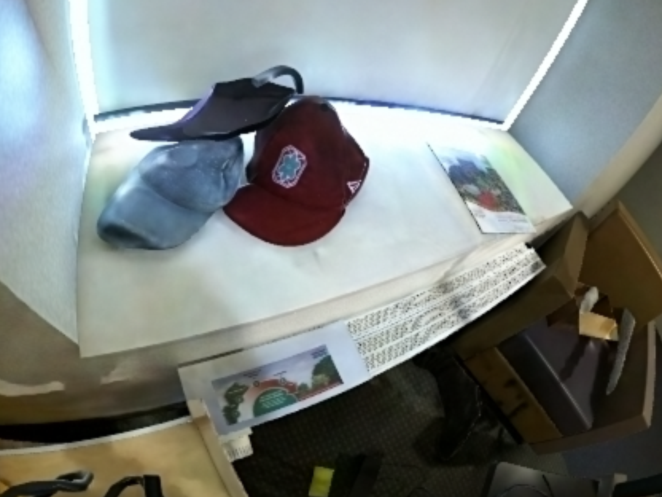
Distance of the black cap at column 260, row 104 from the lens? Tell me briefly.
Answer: Maybe 45 cm.
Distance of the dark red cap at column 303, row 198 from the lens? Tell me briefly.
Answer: Maybe 41 cm.
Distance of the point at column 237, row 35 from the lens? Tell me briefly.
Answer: Maybe 39 cm.
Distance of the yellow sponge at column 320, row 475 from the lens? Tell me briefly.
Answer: Maybe 82 cm.
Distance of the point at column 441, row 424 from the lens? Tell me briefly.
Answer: Maybe 105 cm.
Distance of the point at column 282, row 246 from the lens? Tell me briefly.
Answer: Maybe 39 cm.
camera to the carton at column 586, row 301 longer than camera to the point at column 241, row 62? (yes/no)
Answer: Yes
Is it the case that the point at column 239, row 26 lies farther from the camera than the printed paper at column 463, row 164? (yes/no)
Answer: No
